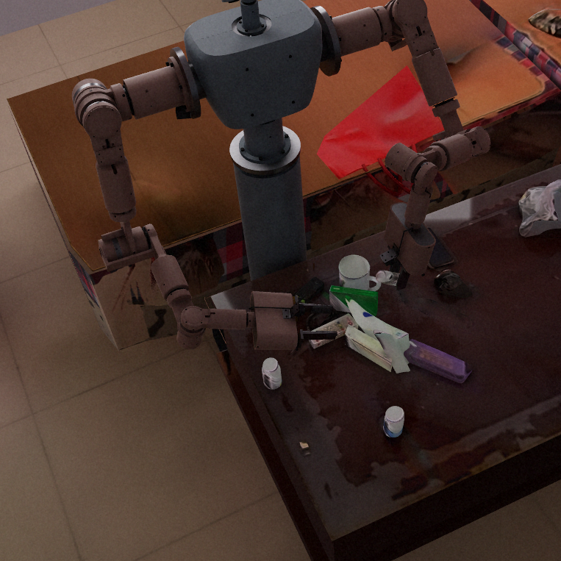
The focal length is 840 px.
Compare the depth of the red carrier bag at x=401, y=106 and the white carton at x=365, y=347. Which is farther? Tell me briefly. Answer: The red carrier bag is further away.
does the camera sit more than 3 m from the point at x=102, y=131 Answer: Nope
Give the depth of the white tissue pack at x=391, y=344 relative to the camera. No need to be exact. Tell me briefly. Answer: About 2.1 m from the camera.
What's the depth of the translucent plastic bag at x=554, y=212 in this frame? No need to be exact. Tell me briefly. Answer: The camera is 2.3 m from the translucent plastic bag at x=554, y=212.
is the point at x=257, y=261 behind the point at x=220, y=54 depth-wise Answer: Yep
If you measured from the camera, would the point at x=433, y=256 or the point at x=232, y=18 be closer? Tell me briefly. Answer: The point at x=232, y=18 is closer.
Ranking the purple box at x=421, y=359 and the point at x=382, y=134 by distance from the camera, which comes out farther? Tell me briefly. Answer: I think the point at x=382, y=134.
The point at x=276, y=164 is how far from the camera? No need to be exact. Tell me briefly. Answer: Somewhere near 2.1 m.
